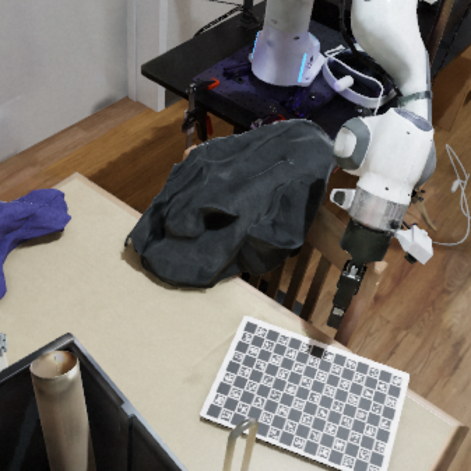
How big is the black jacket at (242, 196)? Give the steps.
Real size: about 37.7 cm
Edge pixels: (184, 287), (293, 118)
Apparent size = sqrt((293 - 184)^2 + (287 - 118)^2) = 201 px
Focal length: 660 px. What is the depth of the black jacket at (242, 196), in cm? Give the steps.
Distance from the camera = focal length * real size / apparent size = 660 * 37.7 / 201 = 123.8 cm
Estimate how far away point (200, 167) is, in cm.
117.6
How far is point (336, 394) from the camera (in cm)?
106.3
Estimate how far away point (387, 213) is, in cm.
99.3
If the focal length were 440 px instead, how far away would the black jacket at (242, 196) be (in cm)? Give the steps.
Distance from the camera = focal length * real size / apparent size = 440 * 37.7 / 201 = 82.5 cm
